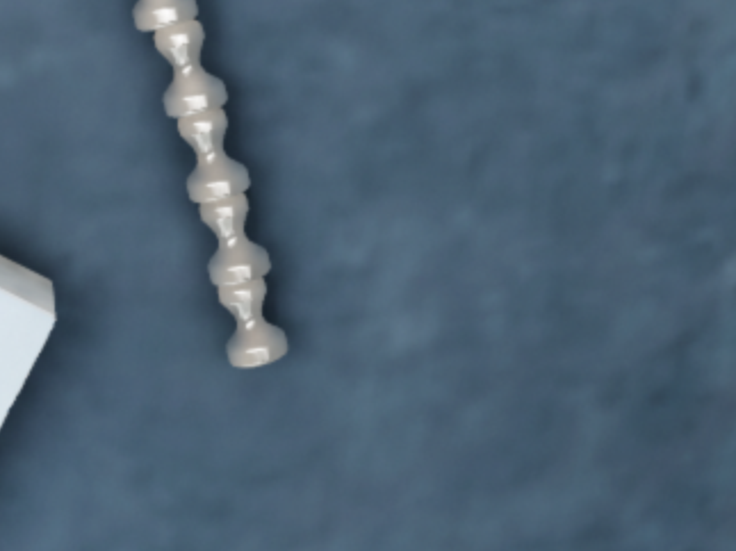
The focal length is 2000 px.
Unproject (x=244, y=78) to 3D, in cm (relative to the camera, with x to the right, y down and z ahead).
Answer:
(-2.2, -3.6, 36.2)

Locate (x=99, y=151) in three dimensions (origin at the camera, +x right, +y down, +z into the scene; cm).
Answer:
(-4.8, -2.2, 36.0)

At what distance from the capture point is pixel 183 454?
0.376 m

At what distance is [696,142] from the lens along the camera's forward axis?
0.380 meters

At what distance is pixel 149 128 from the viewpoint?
36.1 centimetres

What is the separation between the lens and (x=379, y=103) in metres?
0.367

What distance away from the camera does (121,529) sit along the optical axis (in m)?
0.377

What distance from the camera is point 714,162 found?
1.251 ft

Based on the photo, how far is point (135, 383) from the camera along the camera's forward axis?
0.371 metres

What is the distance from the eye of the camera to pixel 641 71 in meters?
0.375

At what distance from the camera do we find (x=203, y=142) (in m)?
0.353

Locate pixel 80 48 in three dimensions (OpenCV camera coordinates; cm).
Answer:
(-5.1, -4.0, 35.5)
